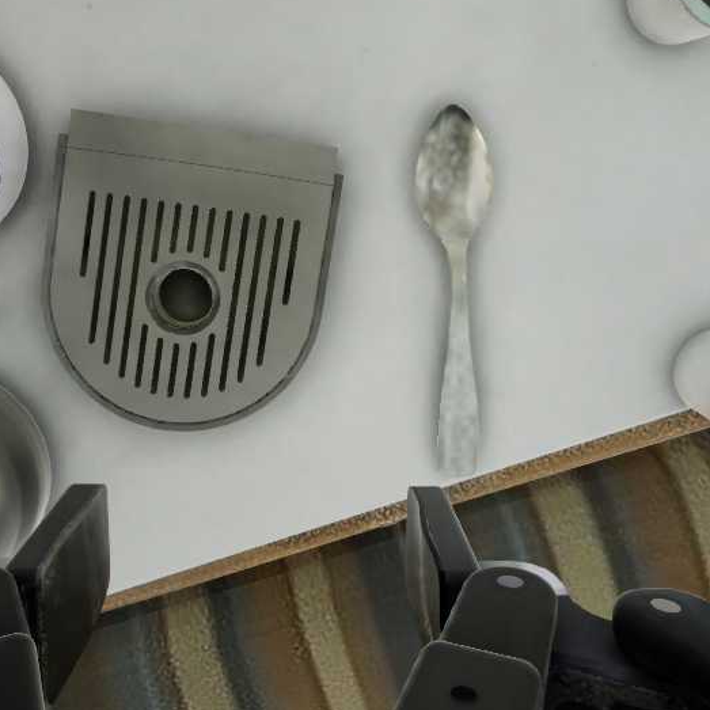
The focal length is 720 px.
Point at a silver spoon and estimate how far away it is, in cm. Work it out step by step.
Location: (463, 177)
Edge pixels: (454, 104), (454, 477)
Size in pixels = 477 − 104 = 373 px
Physical size ≈ 15.4 cm
Depth = focal length × physical size / size in pixels = 720 × 15.4 / 373 = 29.7 cm
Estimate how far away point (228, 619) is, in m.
0.376
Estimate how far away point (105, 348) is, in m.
0.286
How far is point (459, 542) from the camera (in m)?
0.115
